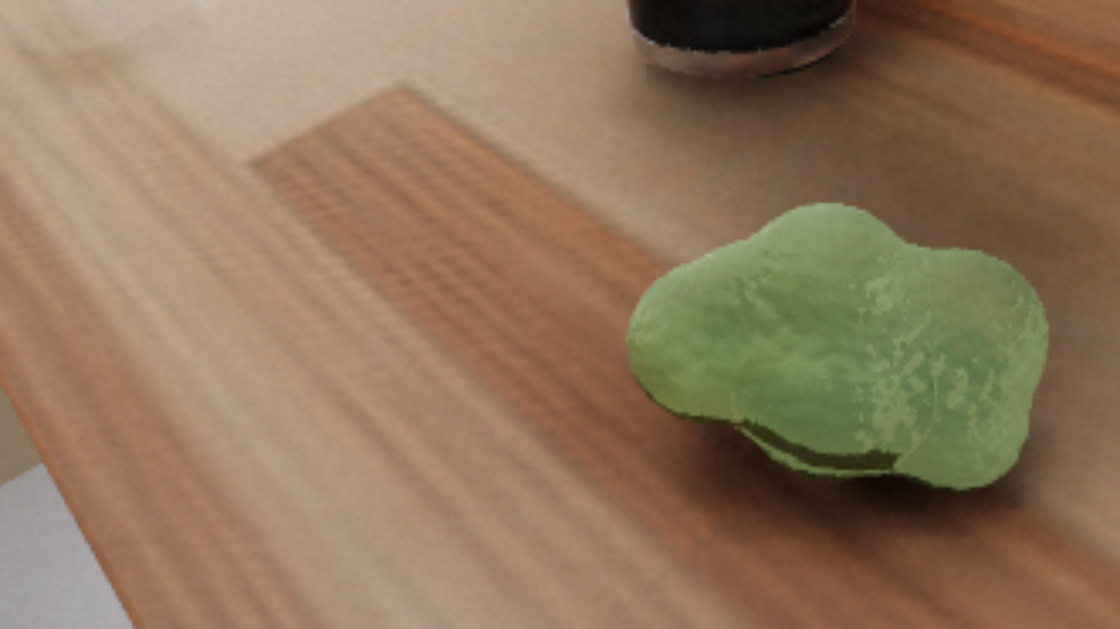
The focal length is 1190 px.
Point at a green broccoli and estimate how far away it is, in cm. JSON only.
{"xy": [857, 397], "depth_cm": 10.7}
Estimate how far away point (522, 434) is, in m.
0.137
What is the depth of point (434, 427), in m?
0.141
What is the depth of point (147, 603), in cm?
12.8
